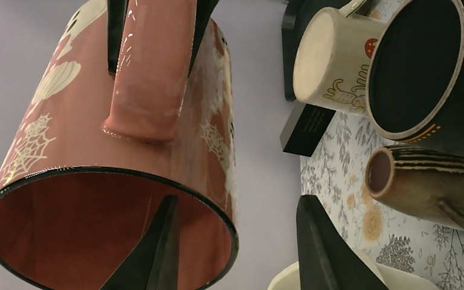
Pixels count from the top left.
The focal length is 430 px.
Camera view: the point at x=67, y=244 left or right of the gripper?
left

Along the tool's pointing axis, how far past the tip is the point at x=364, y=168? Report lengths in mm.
About 315 mm, forward only.

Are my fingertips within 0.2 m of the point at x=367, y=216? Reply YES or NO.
NO

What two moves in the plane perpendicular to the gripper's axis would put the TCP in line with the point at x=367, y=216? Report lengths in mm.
Go 153 mm to the right and 206 mm down.

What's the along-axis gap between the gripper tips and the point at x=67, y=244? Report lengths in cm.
0.7 cm.

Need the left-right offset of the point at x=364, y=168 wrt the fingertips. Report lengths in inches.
6.2 in to the right, approximately.

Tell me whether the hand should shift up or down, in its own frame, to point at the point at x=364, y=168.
In gripper coordinates, the vertical direction toward the point at x=364, y=168 is down.

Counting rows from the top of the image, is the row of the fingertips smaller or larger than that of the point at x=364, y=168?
The row number is larger for the fingertips.

